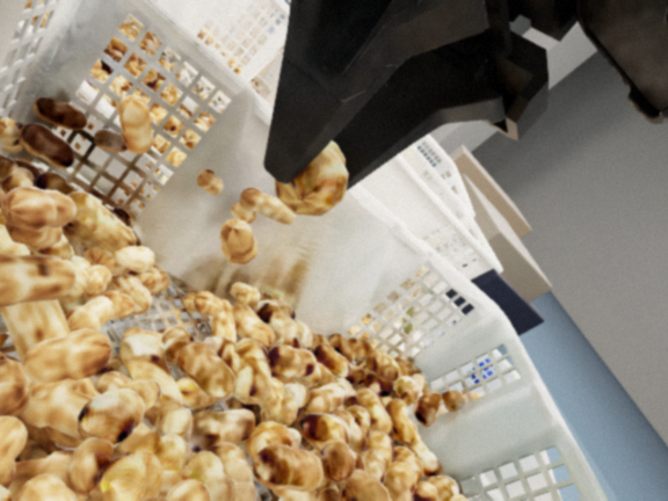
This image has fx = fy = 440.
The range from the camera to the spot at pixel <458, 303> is 1492 mm.
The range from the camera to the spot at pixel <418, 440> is 406 mm.
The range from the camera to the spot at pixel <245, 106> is 311 mm.
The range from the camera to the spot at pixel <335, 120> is 133 mm.
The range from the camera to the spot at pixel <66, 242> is 230 mm.
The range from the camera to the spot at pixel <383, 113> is 174 mm.
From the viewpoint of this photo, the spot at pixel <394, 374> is 421 mm away.
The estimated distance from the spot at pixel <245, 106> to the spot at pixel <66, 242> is 154 mm.
